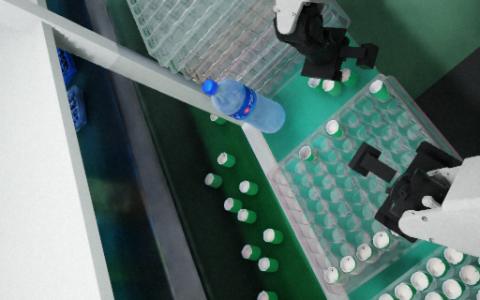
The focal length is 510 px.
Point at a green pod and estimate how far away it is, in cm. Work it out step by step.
Pixel: (348, 82)
Endpoints: (348, 68), (349, 86)
Span in the image = sqrt((349 - 348)**2 + (86 - 68)**2) = 18 px
Physical span ~ 3.9 cm
Distance = focal length * physical span / span in the image = 510 * 3.9 / 18 = 110.5 cm
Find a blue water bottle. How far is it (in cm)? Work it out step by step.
Pixel: (238, 100)
Endpoints: (241, 120), (256, 92)
Span in the image = sqrt((256 - 241)**2 + (120 - 92)**2) = 32 px
Physical span ~ 7.0 cm
Distance = focal length * physical span / span in the image = 510 * 7.0 / 32 = 111.6 cm
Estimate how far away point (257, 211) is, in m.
1.189
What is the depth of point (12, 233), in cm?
72.8
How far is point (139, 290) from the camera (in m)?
1.384
